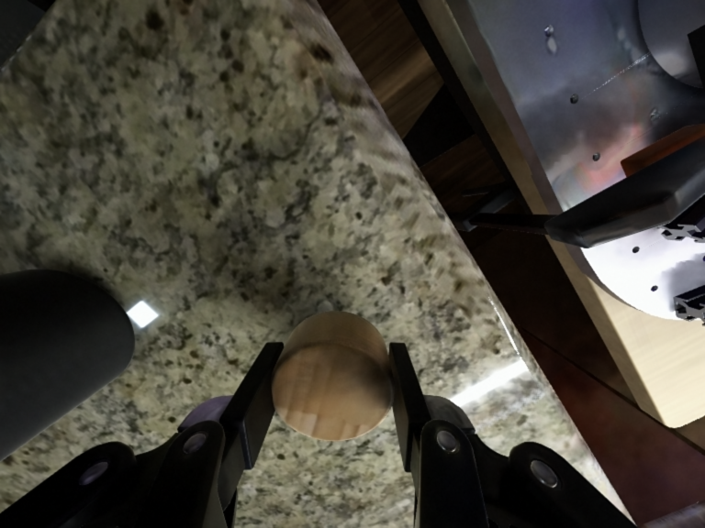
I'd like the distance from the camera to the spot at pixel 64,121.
It's roughly 9.5 cm from the lens.
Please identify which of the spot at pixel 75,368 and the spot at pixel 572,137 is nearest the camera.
The spot at pixel 75,368 is nearer.
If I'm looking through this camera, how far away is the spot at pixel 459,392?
I'd estimate 13.5 cm.
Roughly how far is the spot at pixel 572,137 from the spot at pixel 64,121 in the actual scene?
My estimate is 27.8 cm.
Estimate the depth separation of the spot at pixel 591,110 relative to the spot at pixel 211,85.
The spot at pixel 591,110 sits 4.2 cm further back.
